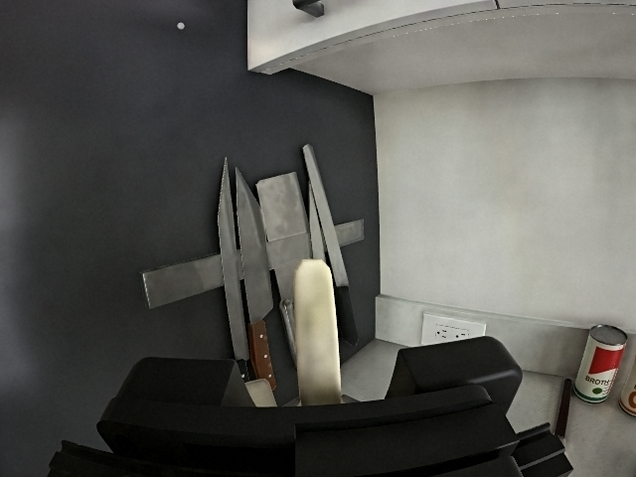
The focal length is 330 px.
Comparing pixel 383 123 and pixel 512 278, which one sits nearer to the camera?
pixel 512 278

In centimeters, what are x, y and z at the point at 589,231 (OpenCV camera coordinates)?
(44.9, -1.2, 40.6)

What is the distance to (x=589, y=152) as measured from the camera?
1.261 ft

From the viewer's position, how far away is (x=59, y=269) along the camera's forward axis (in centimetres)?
22.6

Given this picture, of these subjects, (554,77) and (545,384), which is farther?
(545,384)

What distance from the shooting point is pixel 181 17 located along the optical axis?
288 mm

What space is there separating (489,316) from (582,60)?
0.453 m

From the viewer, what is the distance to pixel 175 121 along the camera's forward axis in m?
0.307

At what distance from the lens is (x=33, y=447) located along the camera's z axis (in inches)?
7.25

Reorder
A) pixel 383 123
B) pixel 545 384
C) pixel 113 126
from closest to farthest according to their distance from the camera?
pixel 113 126 → pixel 545 384 → pixel 383 123

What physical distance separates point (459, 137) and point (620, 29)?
13.88 inches

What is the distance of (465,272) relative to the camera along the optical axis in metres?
0.566

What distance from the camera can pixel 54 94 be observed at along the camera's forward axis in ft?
0.665

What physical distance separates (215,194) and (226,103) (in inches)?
4.34

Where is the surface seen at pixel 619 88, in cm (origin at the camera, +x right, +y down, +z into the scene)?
(48.7, -24.2, 32.2)

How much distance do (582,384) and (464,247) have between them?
1.089 feet

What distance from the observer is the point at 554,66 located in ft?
1.125
